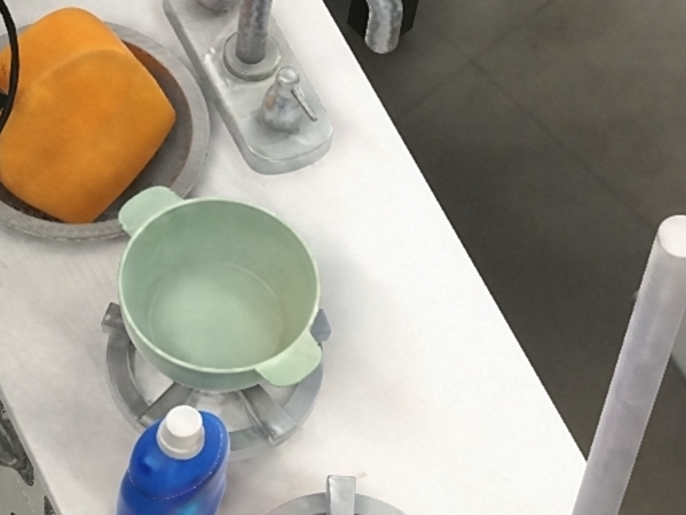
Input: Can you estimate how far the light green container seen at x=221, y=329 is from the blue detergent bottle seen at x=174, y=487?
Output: 0.15 m
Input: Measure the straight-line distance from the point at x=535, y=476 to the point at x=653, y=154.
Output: 1.24 m
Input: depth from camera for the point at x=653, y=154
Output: 3.29 m
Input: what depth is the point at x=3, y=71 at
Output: 2.14 m
